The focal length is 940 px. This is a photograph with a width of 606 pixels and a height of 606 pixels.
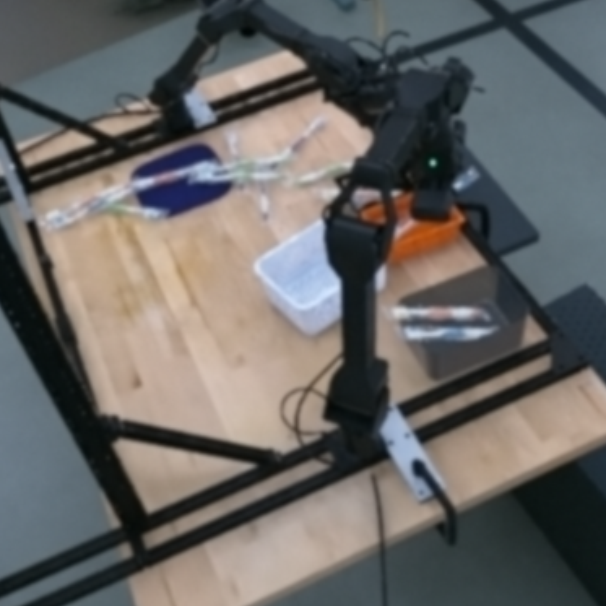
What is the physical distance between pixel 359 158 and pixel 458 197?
118.1 centimetres

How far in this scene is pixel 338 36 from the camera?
356.1 centimetres

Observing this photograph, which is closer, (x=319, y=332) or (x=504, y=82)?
(x=319, y=332)

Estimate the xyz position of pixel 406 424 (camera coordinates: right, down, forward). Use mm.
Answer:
(159, 186, 1433)

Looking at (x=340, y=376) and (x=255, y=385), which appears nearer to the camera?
(x=340, y=376)

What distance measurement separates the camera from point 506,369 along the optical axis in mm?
1499

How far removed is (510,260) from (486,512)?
0.81 meters

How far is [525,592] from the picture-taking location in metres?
2.03

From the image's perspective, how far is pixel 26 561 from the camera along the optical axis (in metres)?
2.25

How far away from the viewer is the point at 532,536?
2.11 m

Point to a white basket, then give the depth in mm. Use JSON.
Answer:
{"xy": [306, 312], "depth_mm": 1552}

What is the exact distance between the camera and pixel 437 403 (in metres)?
1.48

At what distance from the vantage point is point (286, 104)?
6.751 ft

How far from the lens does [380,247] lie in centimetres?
116.5

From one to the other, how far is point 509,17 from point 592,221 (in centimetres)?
113.7

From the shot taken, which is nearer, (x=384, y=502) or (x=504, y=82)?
(x=384, y=502)

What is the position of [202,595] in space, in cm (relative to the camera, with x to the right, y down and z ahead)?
(-14.0, 40.8, 132.2)

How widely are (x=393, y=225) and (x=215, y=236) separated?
0.69 meters
